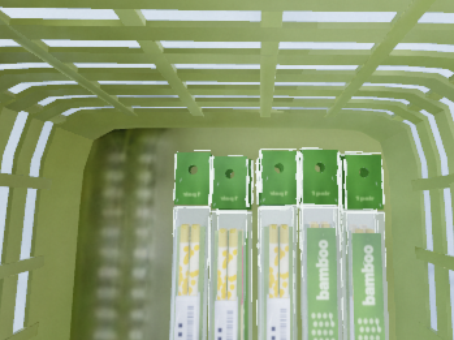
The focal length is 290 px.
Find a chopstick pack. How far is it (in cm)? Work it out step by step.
Position in the image: (281, 226)
Edges: (260, 311), (296, 312)
Apparent size = √((296 - 260)² + (312 - 311)²) = 36 px
Physical size ≈ 2.3 cm
Depth = focal length × physical size / apparent size = 290 × 2.3 / 36 = 18.5 cm
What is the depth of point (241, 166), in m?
0.206
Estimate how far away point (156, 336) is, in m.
0.202
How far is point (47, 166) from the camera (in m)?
0.183
